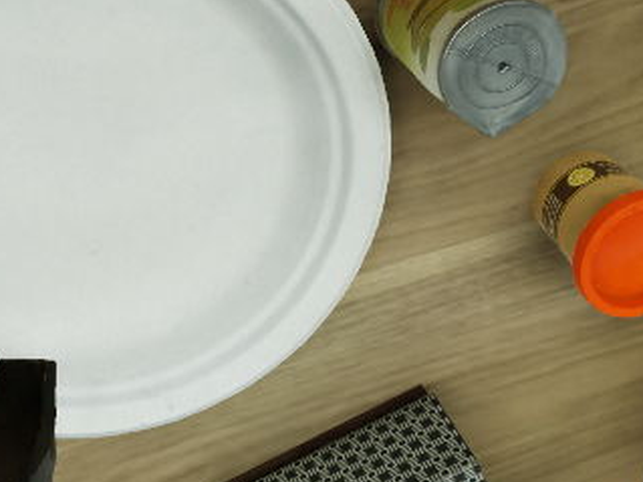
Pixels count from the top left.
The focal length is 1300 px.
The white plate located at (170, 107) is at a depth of 47 cm.
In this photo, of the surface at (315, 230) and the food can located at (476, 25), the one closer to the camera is the food can located at (476, 25).
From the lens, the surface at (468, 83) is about 43 cm away.
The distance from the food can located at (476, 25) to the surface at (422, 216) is 12 cm.
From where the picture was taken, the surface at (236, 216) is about 50 cm away.
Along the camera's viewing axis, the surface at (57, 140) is 46 cm out.
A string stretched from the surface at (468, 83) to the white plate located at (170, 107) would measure 11 cm.
